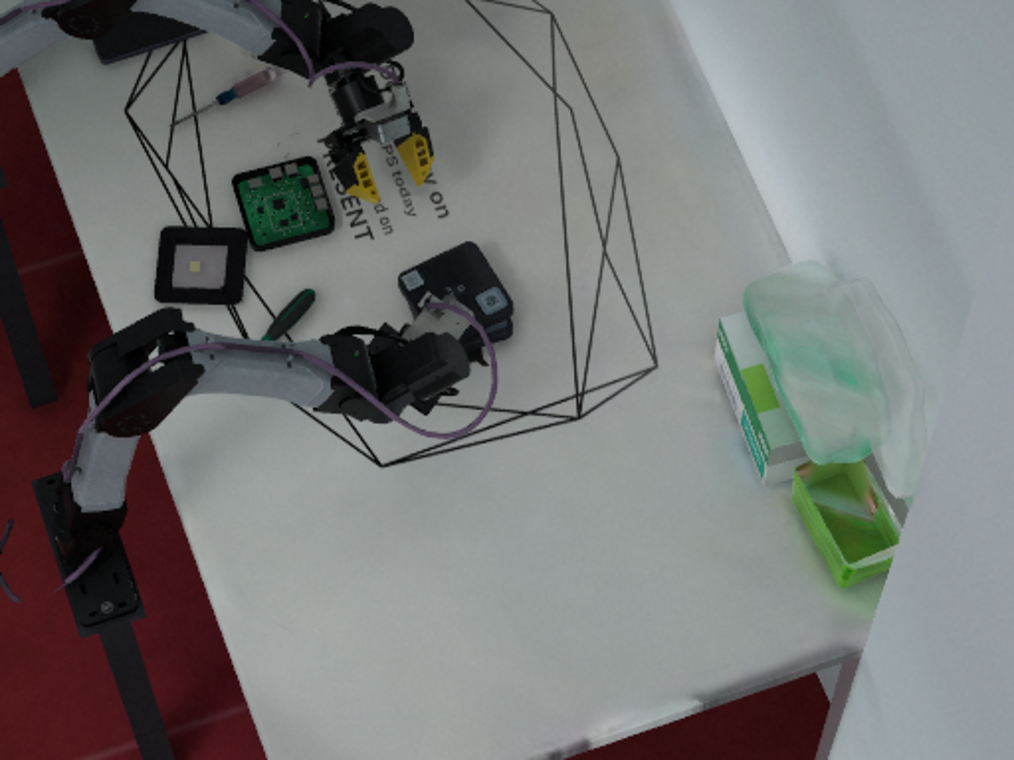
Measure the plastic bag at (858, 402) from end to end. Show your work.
Physical size ≈ 30.8 cm
Edges: (795, 263), (902, 498)
Apparent size = √((902 - 795)² + (498 - 263)²) = 258 px
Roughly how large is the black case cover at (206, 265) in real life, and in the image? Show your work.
Physical size ≈ 11.0 cm
Edges: (156, 263), (245, 267)
Apparent size = √((245 - 156)² + (267 - 263)²) = 89 px
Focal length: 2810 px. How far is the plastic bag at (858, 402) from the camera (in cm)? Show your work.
Depth = focal length × physical size / apparent size = 2810 × 30.8 / 258 = 335.5 cm
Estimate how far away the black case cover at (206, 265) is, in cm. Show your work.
Depth = focal length × physical size / apparent size = 2810 × 11.0 / 89 = 347.3 cm
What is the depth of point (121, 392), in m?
2.951
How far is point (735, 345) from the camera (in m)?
3.310
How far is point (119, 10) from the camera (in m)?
3.261
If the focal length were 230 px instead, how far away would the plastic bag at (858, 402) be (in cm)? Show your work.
Depth = focal length × physical size / apparent size = 230 × 30.8 / 258 = 27.5 cm
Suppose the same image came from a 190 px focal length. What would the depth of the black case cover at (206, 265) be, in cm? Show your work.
Depth = focal length × physical size / apparent size = 190 × 11.0 / 89 = 23.5 cm
